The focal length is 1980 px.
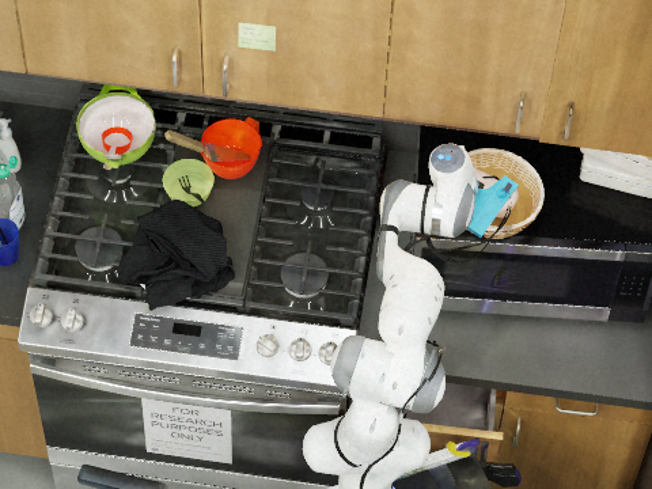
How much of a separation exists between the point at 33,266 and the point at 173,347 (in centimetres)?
38.2

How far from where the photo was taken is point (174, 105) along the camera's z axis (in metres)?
4.74

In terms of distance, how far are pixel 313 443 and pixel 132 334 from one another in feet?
2.13

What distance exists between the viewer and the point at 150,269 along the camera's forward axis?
4.48m

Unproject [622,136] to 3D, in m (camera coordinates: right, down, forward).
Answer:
(0.623, -0.227, 4.164)

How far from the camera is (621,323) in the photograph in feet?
14.97

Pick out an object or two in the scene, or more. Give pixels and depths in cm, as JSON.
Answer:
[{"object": "stove grate", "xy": [46, 247], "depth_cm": 453.6}, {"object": "black cloth", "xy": [170, 258], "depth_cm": 446.7}]

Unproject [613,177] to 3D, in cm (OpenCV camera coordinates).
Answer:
(63.0, -14.7, 435.0)

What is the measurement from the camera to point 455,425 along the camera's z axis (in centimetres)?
456.4

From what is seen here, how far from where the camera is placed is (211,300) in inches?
175.10

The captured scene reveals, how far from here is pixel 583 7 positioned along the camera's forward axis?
385.0 cm

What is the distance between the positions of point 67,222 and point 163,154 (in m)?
0.30

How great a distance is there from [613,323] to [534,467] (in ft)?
1.58

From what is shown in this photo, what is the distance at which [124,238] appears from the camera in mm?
4601

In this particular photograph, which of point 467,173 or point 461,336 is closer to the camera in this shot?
point 467,173

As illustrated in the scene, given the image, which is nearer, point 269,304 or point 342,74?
point 342,74

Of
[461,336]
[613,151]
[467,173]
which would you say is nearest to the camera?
[467,173]

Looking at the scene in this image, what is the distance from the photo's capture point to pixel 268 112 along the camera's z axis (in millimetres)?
4736
